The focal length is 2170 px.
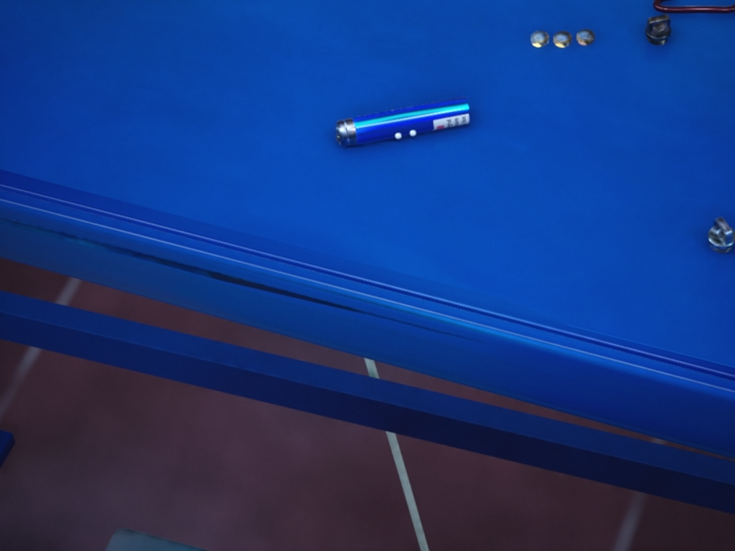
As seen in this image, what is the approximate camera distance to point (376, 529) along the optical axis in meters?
1.94

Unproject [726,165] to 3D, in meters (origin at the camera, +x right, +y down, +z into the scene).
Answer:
(0.165, -0.051, 0.999)

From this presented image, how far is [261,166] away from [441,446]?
1.01m

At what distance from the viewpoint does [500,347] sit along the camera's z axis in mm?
948

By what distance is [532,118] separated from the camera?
3.357 feet

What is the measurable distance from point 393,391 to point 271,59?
0.67 metres

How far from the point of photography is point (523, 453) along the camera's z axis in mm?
1683

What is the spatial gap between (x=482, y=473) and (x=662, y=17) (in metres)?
0.98

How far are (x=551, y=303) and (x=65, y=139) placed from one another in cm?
24.9

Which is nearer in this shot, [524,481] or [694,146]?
[694,146]

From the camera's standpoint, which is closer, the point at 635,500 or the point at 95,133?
the point at 95,133

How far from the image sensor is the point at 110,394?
80.74 inches

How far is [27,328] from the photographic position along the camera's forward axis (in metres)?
1.77

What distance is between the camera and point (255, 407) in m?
2.03

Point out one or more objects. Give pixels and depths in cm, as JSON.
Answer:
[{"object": "dark red carabiner clip", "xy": [690, 8], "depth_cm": 106.1}, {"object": "blue laser pointer", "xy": [414, 120], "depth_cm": 101.2}]

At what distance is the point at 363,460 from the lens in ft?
6.52

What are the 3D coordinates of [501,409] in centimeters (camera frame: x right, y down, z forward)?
(10.4, 10.4, 168.2)
